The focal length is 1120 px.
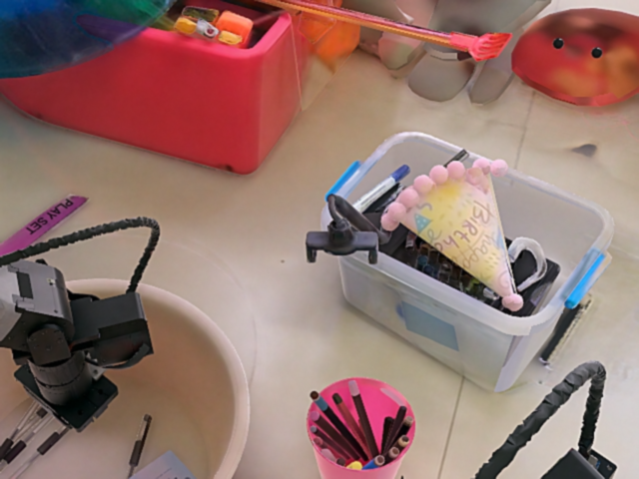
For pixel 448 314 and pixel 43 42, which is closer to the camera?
pixel 448 314

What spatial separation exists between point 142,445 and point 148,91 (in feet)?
1.594

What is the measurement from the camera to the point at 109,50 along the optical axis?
1.455m

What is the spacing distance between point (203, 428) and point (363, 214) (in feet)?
1.079

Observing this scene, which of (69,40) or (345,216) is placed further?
(69,40)

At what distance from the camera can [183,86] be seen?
1.475 m

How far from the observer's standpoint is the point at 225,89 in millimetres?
1449

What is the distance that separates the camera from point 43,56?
4.723 ft

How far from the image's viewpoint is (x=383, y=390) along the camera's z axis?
123.6 centimetres

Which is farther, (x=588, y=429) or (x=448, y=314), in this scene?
(x=448, y=314)

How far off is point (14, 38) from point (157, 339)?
17.16 inches

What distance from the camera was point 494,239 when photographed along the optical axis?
1.329m

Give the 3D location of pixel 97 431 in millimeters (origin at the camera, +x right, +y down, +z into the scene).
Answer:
(-266, 230, 1337)

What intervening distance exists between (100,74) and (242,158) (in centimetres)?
22.5

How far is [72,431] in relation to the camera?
4.385 feet

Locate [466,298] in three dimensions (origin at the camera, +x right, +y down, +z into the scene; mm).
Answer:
(166, 67, 1255)

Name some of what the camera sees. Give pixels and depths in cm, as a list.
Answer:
- clear pen (36,455): 130.5 cm
- yellow party hat (474,240): 131.9 cm
- white marker (359,206): 139.0 cm
- black phone holder (352,238): 122.2 cm
- dark pen (334,422): 124.0 cm

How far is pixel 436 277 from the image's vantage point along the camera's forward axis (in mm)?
1358
